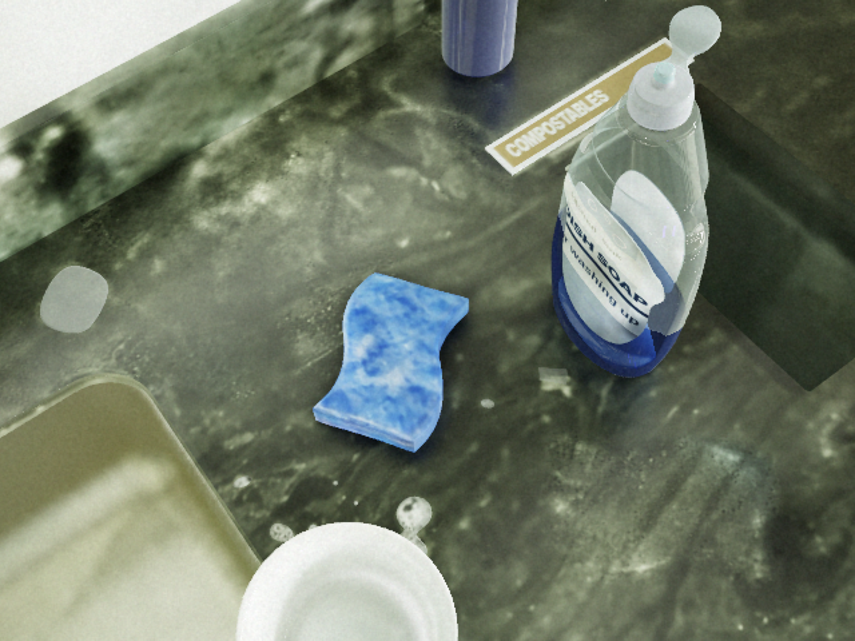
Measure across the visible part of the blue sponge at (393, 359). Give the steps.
Real size ≈ 6.7 cm
Edges: (344, 344), (441, 375)
Apparent size = √((441 − 344)² + (375 − 344)²) = 102 px
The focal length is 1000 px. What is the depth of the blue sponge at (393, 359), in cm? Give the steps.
Distance = focal length × real size ÷ apparent size = 1000 × 6.7 ÷ 102 = 65.7 cm
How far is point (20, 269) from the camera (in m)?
0.74
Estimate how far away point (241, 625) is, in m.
0.54
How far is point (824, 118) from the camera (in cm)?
74.6
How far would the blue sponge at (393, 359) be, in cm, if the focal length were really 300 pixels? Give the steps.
Distance = focal length × real size ÷ apparent size = 300 × 6.7 ÷ 102 = 19.7 cm
